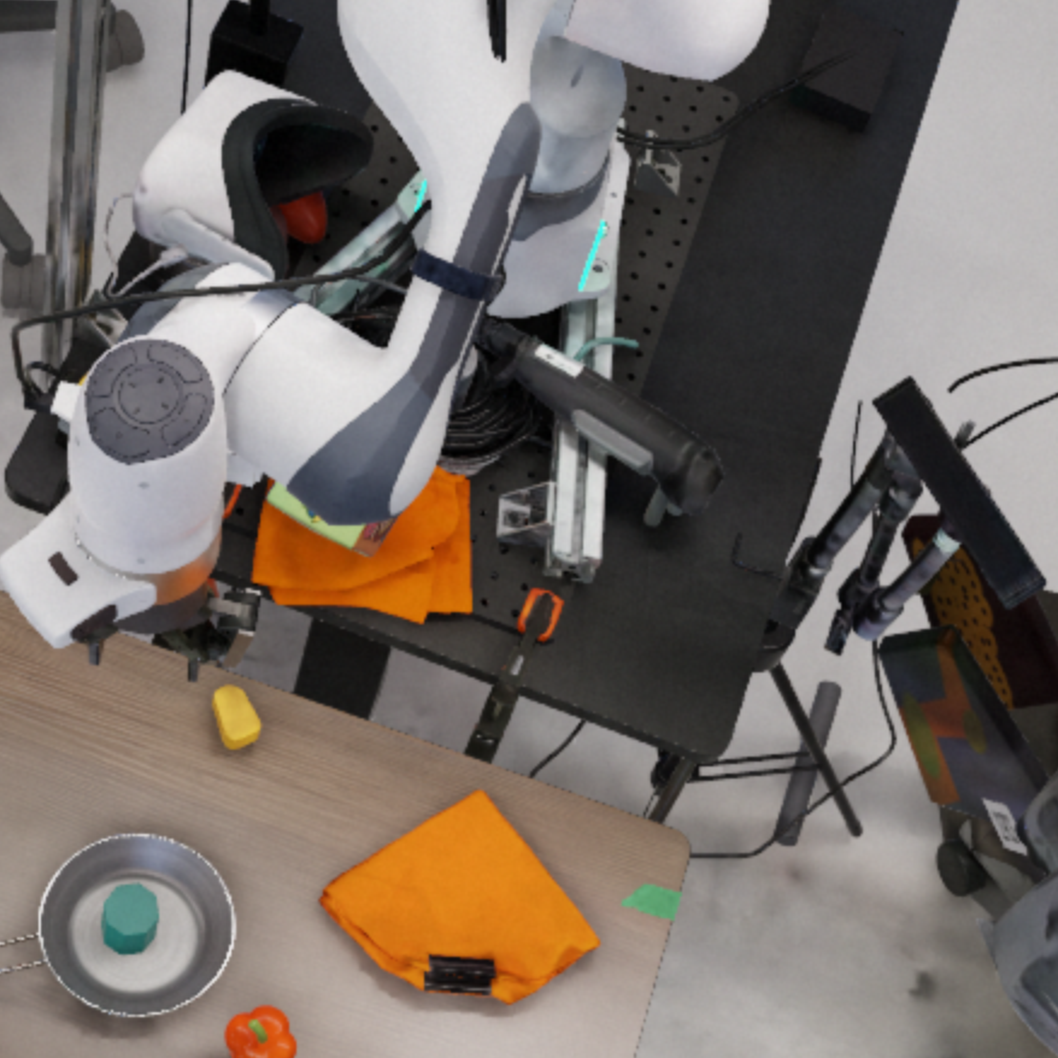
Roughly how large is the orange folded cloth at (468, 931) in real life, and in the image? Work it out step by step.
Real span ~ 14.9 cm
Opposite edges: (398, 838), (519, 999)
Span in the image = sqrt((519 - 398)**2 + (999 - 838)**2) = 201 px
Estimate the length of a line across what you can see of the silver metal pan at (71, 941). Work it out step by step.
Real span ~ 12.2 cm
Opposite edges: (78, 999), (109, 836)
Span in the image = sqrt((109 - 78)**2 + (999 - 836)**2) = 166 px
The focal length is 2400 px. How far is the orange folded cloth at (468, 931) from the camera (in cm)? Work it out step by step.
Distance from the camera = focal length * real span / span in the image = 2400 * 14.9 / 201 = 177.9 cm
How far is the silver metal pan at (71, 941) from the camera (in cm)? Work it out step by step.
Distance from the camera = focal length * real span / span in the image = 2400 * 12.2 / 166 = 176.4 cm
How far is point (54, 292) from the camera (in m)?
1.888
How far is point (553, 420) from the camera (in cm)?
197.4
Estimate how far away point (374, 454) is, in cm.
133.1
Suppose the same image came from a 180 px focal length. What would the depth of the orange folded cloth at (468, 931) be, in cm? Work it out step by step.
Distance from the camera = focal length * real span / span in the image = 180 * 14.9 / 201 = 13.3 cm
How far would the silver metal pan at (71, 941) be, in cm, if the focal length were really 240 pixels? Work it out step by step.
Distance from the camera = focal length * real span / span in the image = 240 * 12.2 / 166 = 17.6 cm
